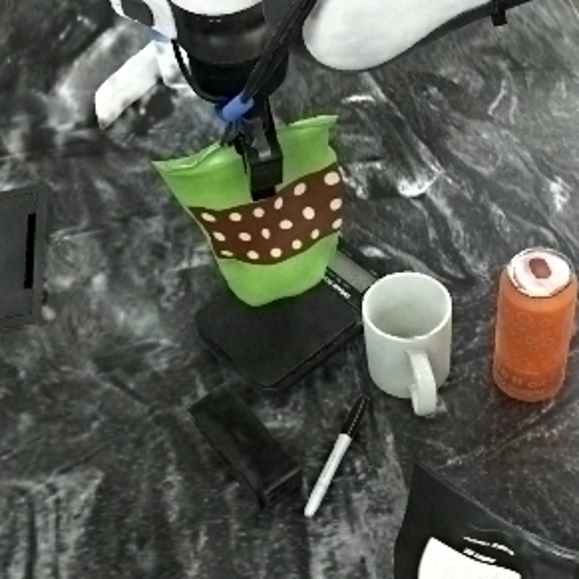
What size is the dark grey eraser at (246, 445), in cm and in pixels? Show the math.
True span ≈ 12.8 cm
Endpoints: (205, 394), (286, 495)
Span in pixels = √((286 − 205)² + (495 − 394)²) = 129 px
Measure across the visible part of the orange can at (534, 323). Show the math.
True span ≈ 6.1 cm
Endpoints: (497, 320), (570, 327)
Span in pixels = √((570 − 497)² + (327 − 320)²) = 73 px
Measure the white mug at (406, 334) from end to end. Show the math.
True span ≈ 12.1 cm
Endpoints: (406, 272), (406, 397)
Span in pixels = 397 − 272 = 125 px
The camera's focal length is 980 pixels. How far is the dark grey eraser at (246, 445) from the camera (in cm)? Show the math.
Depth = focal length × true span / span in pixels = 980 × 12.8 / 129 = 97.2 cm
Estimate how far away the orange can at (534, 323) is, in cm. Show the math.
Depth = focal length × true span / span in pixels = 980 × 6.1 / 73 = 81.9 cm
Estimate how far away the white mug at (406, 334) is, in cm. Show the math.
Depth = focal length × true span / span in pixels = 980 × 12.1 / 125 = 94.9 cm
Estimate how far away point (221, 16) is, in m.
0.659
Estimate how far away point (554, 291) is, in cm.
81.4
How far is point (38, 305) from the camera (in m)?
1.100
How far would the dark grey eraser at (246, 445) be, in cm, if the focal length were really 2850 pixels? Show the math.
Depth = focal length × true span / span in pixels = 2850 × 12.8 / 129 = 282.8 cm
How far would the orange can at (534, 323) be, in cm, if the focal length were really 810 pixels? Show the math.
Depth = focal length × true span / span in pixels = 810 × 6.1 / 73 = 67.7 cm
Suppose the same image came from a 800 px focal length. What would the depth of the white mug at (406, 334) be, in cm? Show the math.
Depth = focal length × true span / span in pixels = 800 × 12.1 / 125 = 77.4 cm
